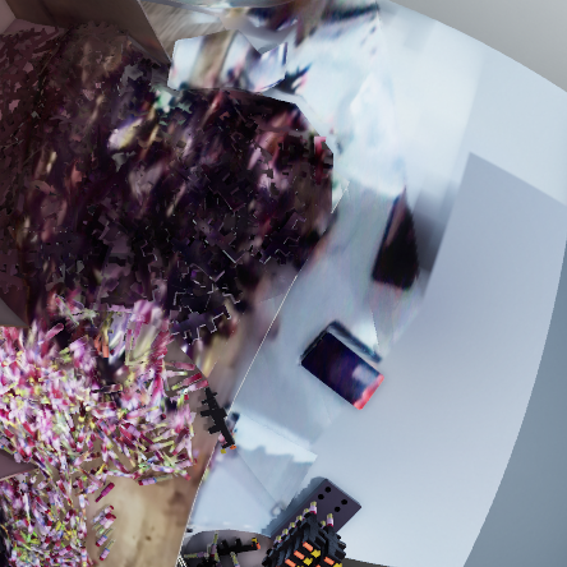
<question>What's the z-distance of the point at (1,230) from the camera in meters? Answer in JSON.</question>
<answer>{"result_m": 0.548}</answer>
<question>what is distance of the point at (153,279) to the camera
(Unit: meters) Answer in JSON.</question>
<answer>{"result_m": 0.616}</answer>
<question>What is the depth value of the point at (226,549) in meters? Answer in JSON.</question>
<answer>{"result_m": 0.691}</answer>
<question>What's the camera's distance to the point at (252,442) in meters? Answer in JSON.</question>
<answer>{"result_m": 0.617}</answer>
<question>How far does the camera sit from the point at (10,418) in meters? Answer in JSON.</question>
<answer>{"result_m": 0.545}</answer>
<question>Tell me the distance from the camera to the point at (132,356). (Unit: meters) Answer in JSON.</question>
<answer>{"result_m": 0.587}</answer>
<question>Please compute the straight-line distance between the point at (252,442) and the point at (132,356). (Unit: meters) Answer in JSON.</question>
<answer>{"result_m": 0.240}</answer>
